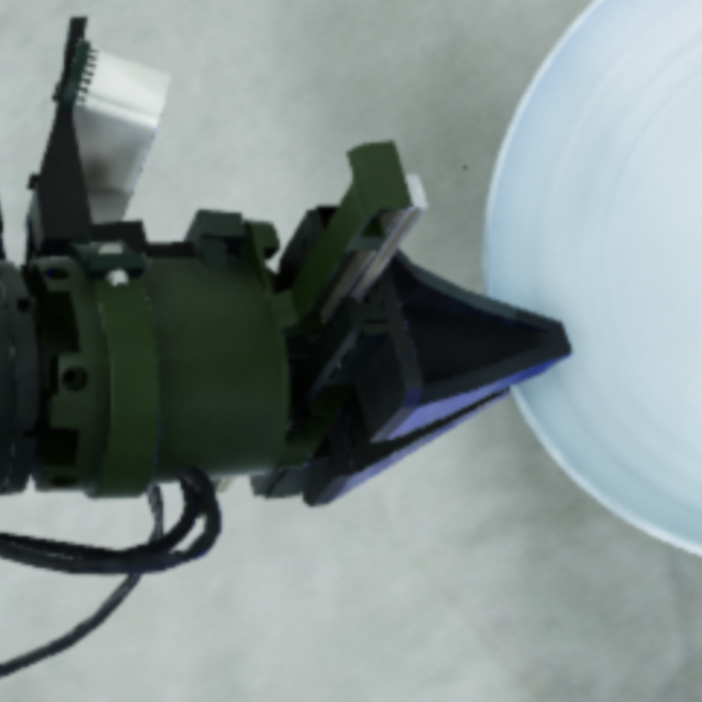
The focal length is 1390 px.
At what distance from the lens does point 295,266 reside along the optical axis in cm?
36.6

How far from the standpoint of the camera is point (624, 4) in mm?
418

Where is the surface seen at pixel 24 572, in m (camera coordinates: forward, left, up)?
(0.635, 0.144, -0.098)

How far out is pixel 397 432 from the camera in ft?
1.194

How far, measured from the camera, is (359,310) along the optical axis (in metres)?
0.347

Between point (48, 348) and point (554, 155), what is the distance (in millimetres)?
173

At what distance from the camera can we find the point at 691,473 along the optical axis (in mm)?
387

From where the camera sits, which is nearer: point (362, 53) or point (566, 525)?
point (566, 525)

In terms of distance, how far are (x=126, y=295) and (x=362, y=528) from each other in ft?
0.761

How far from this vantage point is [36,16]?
72.1cm

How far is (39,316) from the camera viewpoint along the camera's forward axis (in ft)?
1.127

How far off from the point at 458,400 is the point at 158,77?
119 millimetres

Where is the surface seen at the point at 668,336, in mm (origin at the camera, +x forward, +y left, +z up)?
(403, -93, 4)

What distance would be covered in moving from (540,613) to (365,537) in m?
0.081

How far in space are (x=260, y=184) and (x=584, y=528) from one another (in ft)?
0.720

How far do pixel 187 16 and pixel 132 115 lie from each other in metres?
0.306

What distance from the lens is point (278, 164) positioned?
2.011ft

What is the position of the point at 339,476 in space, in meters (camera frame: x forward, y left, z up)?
(0.383, 0.003, -0.034)

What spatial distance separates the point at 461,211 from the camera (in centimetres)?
55.6
